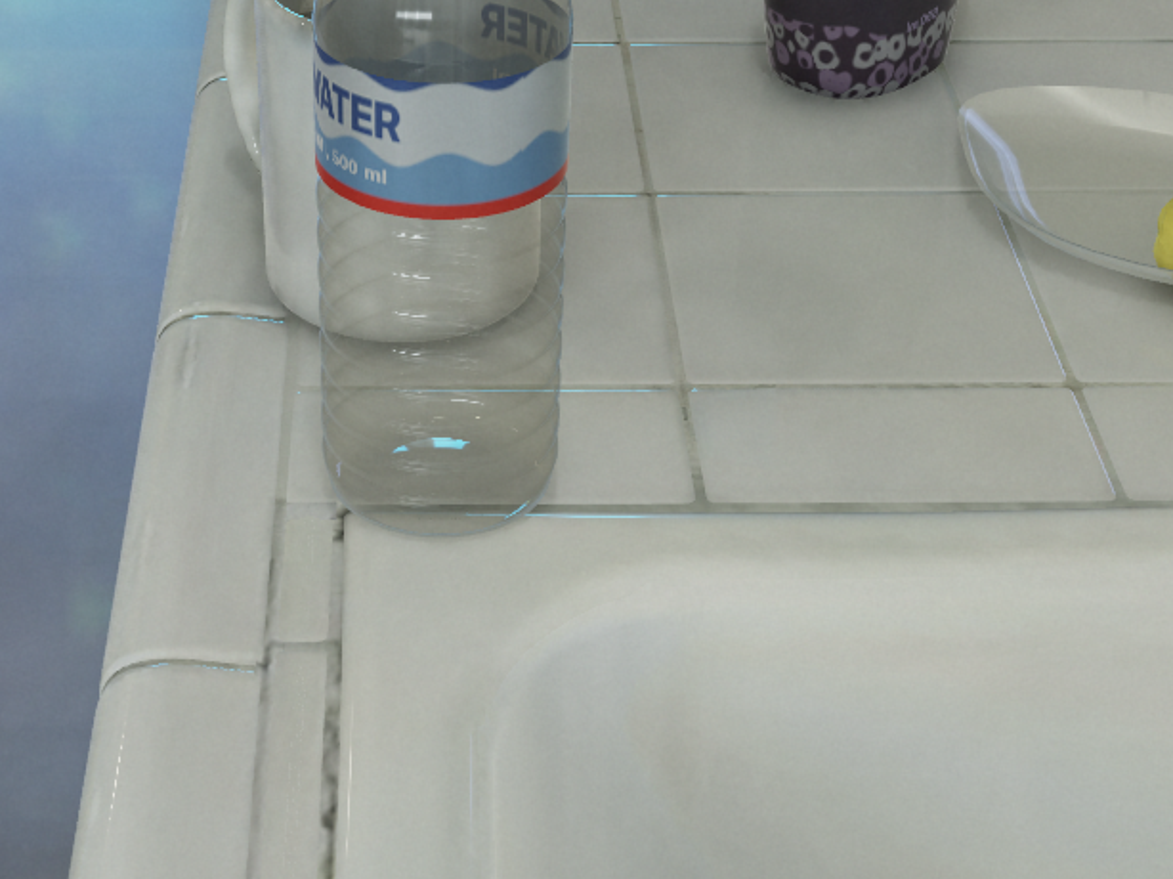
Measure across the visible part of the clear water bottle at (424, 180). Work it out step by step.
Actual span ≈ 6.1 cm
Edges: (317, 180), (566, 180)
Apparent span = 566 − 317 = 249 px
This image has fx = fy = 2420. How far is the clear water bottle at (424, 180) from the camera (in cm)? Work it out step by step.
Distance from the camera = focal length × actual span / apparent span = 2420 × 6.1 / 249 = 59.3 cm
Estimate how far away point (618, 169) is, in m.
0.799
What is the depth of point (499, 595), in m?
0.604
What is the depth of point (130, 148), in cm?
273.1
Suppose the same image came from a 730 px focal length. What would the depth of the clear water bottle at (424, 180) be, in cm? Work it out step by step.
Distance from the camera = focal length × actual span / apparent span = 730 × 6.1 / 249 = 17.9 cm
